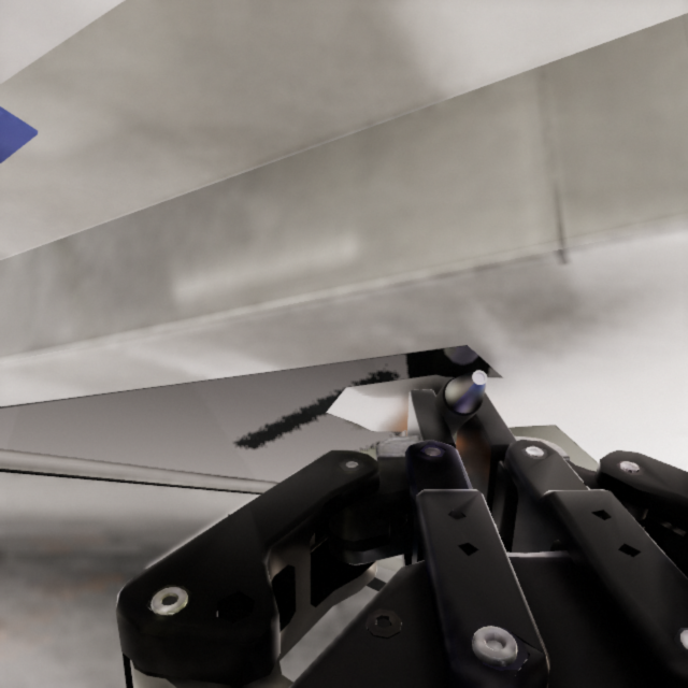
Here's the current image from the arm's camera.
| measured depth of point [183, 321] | 11.9 centimetres |
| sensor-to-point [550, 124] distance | 9.0 centimetres |
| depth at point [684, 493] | 10.8 centimetres |
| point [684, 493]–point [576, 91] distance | 7.7 centimetres |
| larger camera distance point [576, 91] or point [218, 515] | Point [218, 515] |
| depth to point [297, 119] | 8.1 centimetres |
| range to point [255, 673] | 7.6 centimetres |
